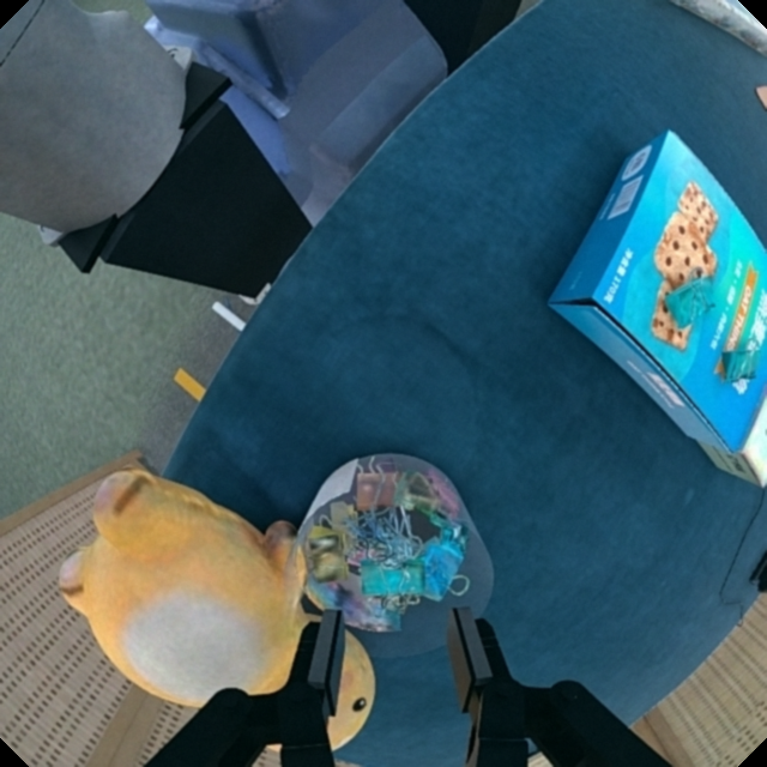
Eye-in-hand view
which direction should the robot hand go, and how much, to face the spot at pixel 96,227 straight on
Answer in a sentence.
Answer:
Lining the jaws up with the spot at pixel 96,227 requires a translation of 206 millimetres to the left and 192 millimetres up.
Moving forward 100 millimetres along where it's aimed, does the hand stay short of the teal binder clip at 374,577? Write 1 for yes and 0 for no.
Answer:
0
If you want to line up with the spot at pixel 225,615, is it a left or a right move? Answer in a sentence.
Answer:
Horizontally, the spot at pixel 225,615 is offset from the gripper to the left.
Please estimate how far the spot at pixel 96,227 lies ahead of the gripper tips along its pointing axis. Answer in a sentence.
Answer:
In the pointing direction, the distance still to close between the jaws and the spot at pixel 96,227 is 94 millimetres.
